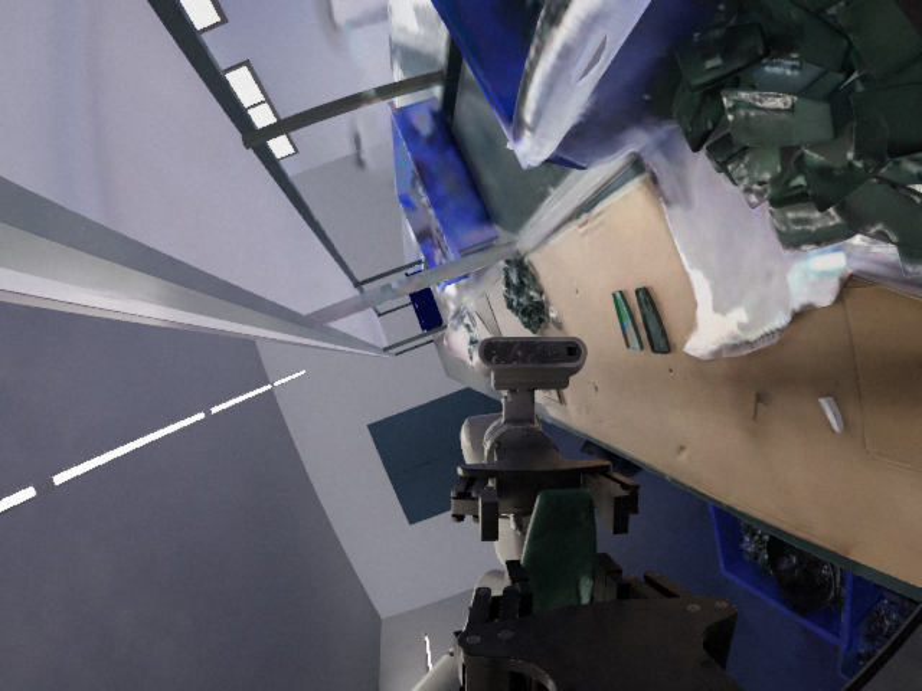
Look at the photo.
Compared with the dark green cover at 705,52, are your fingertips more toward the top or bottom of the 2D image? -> The fingertips are nearer the bottom of the 2D image than the dark green cover at 705,52.
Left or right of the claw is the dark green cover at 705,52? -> The answer is right.
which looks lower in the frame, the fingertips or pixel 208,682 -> Pixel 208,682 is lower in the frame.
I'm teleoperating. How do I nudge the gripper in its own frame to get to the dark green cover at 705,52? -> Shift 4.4 inches to the right, 11.3 inches up and 0.6 inches forward.
